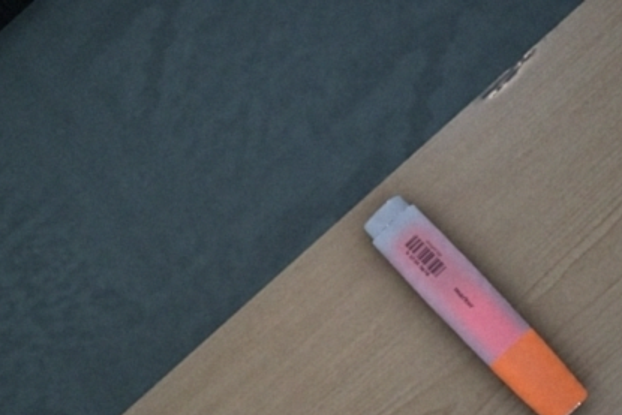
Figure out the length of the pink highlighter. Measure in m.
around 0.121 meters
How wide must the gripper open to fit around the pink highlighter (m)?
around 0.025 meters
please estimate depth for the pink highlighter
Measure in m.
around 0.448 meters
